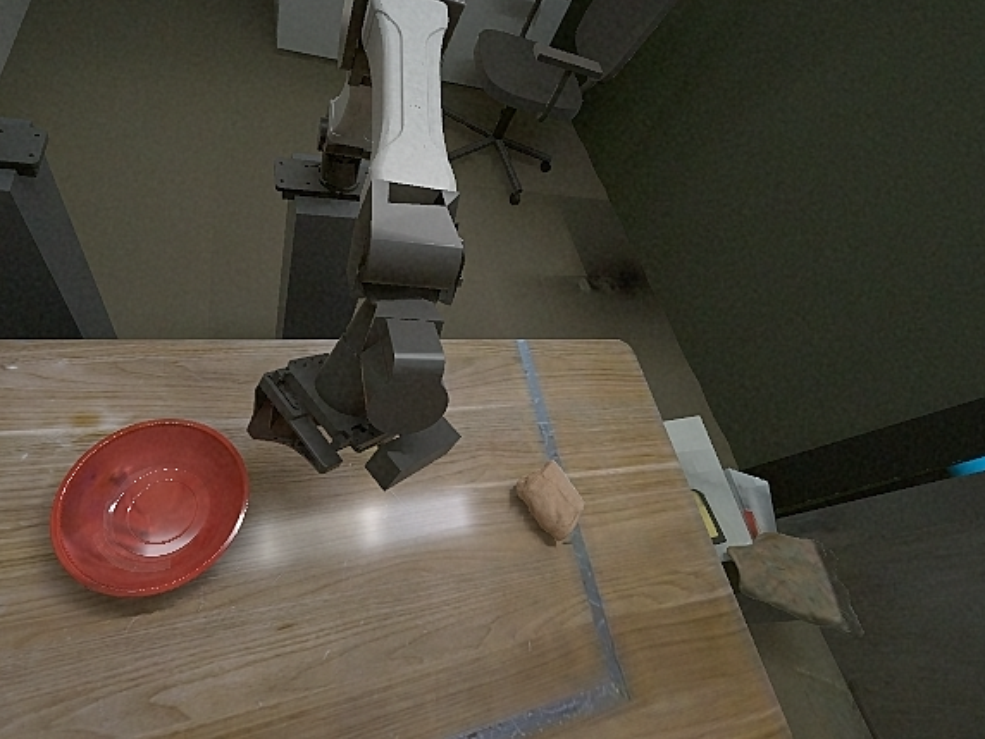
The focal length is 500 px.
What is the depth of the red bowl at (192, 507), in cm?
49.1
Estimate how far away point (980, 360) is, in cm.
131.3
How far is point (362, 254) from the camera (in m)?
0.360
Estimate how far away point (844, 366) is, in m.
1.617
